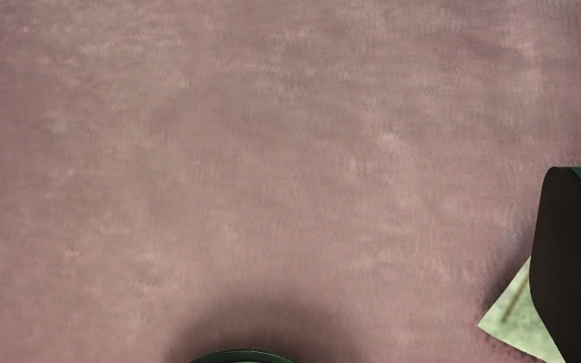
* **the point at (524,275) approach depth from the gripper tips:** 13 centimeters.
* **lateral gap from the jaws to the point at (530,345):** Right 9 centimeters.
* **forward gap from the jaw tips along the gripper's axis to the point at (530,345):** 11 centimeters.
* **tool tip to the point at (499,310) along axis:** 13 centimeters.
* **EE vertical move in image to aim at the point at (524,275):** Down.
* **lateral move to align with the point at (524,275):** Right 10 centimeters.
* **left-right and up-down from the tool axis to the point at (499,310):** Right 9 centimeters, down 10 centimeters.
